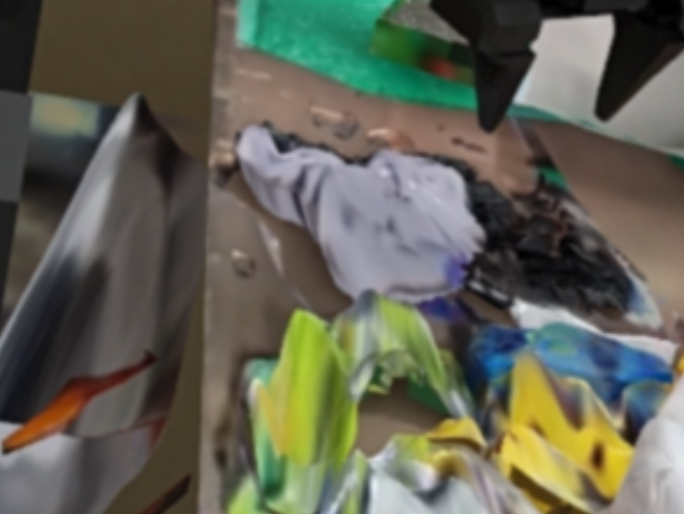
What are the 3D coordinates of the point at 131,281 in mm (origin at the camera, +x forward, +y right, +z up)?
(2474, -151, -17)

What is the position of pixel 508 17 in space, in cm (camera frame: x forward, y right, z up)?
(201.1, 9.6, 13.9)

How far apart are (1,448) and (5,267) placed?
0.273 m

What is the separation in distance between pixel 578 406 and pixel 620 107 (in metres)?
0.251

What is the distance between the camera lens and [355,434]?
187.3 centimetres

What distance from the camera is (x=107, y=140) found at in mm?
2547

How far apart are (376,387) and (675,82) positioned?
35.9 centimetres

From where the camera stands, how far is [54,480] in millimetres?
2349

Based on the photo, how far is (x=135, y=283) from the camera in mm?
2472

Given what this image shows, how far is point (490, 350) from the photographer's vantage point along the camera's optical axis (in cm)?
199.7

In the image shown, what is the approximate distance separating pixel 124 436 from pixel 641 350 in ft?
1.514

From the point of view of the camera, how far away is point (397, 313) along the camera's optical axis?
1999mm

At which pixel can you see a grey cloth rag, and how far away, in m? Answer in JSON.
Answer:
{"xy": [393, 232], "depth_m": 2.109}

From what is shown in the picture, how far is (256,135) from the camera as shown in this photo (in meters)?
2.155

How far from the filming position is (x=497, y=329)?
202.4 cm
